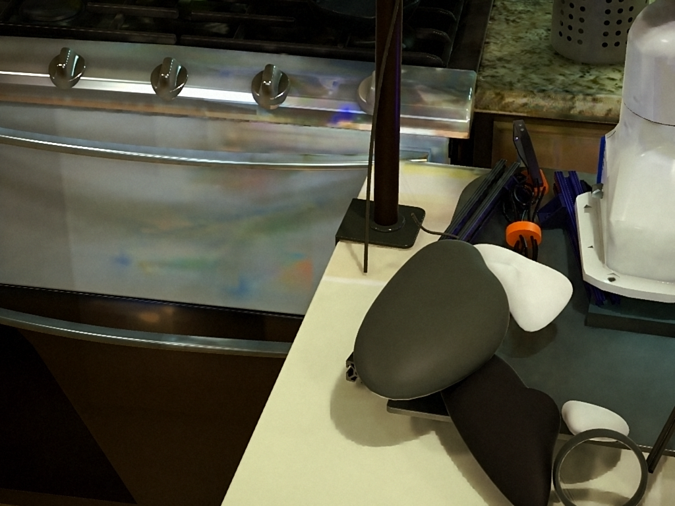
[INFO] true distance the stove grate at (x=239, y=44) to the stove knob at (x=71, y=62): 0.21 metres
[INFO] depth to the spot at pixel (x=123, y=304): 2.26 metres
[INFO] the stove grate at (x=239, y=44) z-depth: 2.12 metres
[INFO] the spot at pixel (x=315, y=112) depth estimate: 2.04 metres
[INFO] the stove knob at (x=71, y=62) range from camera: 2.07 metres
